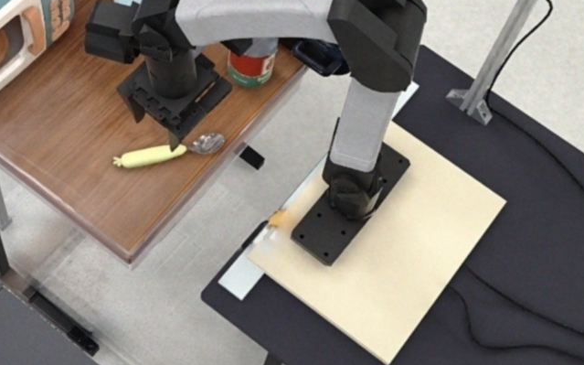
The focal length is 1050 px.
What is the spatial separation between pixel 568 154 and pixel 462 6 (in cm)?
101.2

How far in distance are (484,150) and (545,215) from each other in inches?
4.97

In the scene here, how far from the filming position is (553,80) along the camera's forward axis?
7.928ft

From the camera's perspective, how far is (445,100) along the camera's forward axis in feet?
5.089

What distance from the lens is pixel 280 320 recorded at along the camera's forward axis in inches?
53.88

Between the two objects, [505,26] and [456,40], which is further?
[456,40]

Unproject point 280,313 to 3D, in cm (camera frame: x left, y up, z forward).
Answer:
(1.6, -17.1, 137.3)

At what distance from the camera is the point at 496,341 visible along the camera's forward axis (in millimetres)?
1395

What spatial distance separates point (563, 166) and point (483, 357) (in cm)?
32.1

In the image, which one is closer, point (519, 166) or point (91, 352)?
point (519, 166)

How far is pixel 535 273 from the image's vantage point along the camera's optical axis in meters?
1.446

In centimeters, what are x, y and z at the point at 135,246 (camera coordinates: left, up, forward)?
(20.6, -8.4, 138.1)

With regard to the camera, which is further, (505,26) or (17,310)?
(505,26)

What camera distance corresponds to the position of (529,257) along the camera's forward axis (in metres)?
1.455

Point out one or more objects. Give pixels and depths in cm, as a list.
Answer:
- green handled spoon (205,142): 145.9 cm

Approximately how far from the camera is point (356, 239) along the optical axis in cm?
142.3

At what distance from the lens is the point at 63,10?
1463 millimetres

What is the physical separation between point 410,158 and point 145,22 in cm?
50.9
